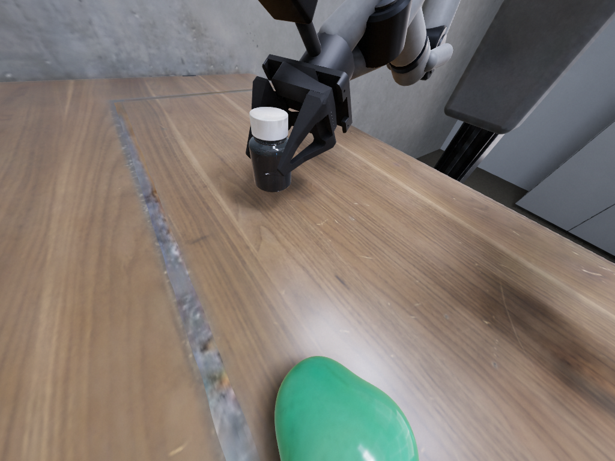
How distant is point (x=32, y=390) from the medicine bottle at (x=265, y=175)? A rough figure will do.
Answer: 24 cm.
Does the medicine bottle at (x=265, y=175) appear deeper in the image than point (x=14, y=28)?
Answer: No.
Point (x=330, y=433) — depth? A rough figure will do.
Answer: 8 cm.
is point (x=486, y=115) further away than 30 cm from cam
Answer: Yes.
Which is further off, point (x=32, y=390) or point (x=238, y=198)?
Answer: Point (x=238, y=198).
